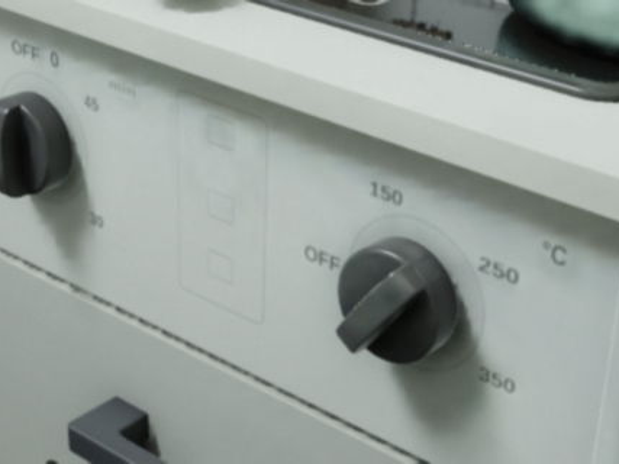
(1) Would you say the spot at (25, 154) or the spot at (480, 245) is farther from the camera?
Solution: The spot at (25, 154)
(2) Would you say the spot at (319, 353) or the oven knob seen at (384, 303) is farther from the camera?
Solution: The spot at (319, 353)
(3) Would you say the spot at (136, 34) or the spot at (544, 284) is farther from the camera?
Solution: The spot at (136, 34)
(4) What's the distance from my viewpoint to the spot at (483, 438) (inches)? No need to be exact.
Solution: Approximately 17 inches
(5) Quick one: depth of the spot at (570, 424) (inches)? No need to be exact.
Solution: Approximately 16 inches
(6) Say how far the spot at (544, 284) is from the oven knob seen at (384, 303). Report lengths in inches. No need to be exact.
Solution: Approximately 2 inches
